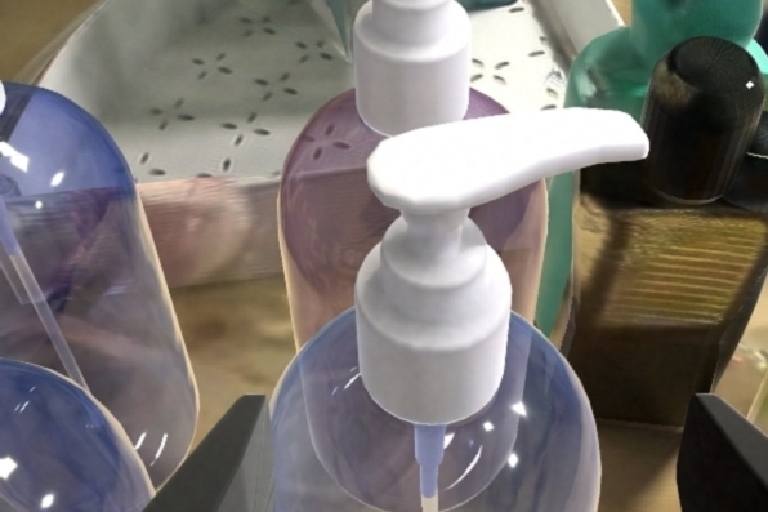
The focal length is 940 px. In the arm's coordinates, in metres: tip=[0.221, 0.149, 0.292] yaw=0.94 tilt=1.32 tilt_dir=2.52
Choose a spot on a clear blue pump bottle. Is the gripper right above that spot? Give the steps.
Clear blue pump bottle: at (463, 457)
Where the gripper would land: below the picture
Gap right in the picture: about 0.001 m
Gap up in the picture: about 0.024 m
Picture right, in the arm's axes = (cos(yaw), sin(yaw)) = (cos(0.94), sin(0.94)) = (0.590, 0.808)
Picture up, in the arm's axes = (-sin(yaw), cos(yaw)) = (-0.808, 0.590)
Move = gap right * picture right + gap up * picture up = 0.001 * (0.590, 0.808) + 0.024 * (-0.808, 0.590) = (-0.019, 0.015) m
Target = tip + move = (0.221, 0.149) + (-0.019, 0.015) = (0.202, 0.164) m
Length of the move = sqrt((-0.019)^2 + 0.015^2) = 0.024 m
Lined up (within 0.02 m)? 0.024 >= 0.02, so no
